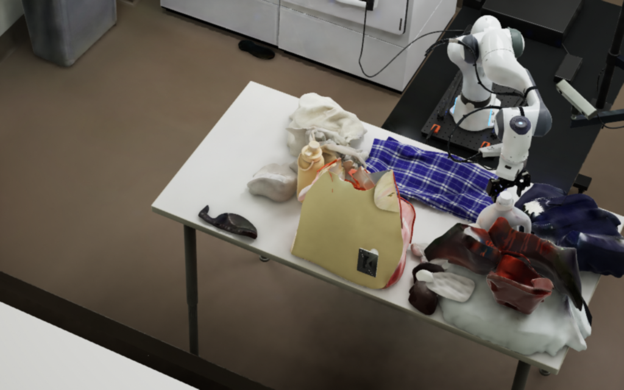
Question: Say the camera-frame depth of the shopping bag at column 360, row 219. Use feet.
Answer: 14.4 ft

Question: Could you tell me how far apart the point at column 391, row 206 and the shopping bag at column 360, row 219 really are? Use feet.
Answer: 0.4 ft

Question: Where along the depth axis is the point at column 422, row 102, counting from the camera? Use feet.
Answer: 17.3 ft

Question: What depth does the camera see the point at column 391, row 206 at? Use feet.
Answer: 14.4 ft

